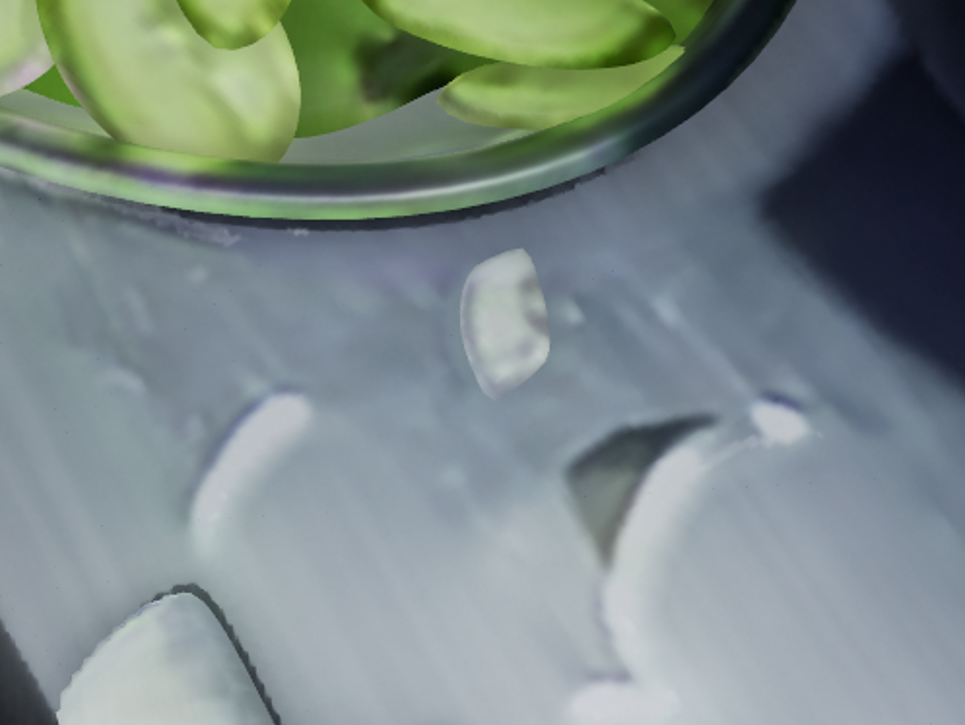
<question>Give the true size of the onion crumb along its longest axis. Measure in inches. Number only.</question>
<answer>0.6</answer>
<question>Looking at the picture, what's the actual width of the onion crumb (inches)? Number only.</question>
<answer>0.4</answer>
<question>What's the camera depth reading for the onion crumb (inches)? Number only.</question>
<answer>7.2</answer>
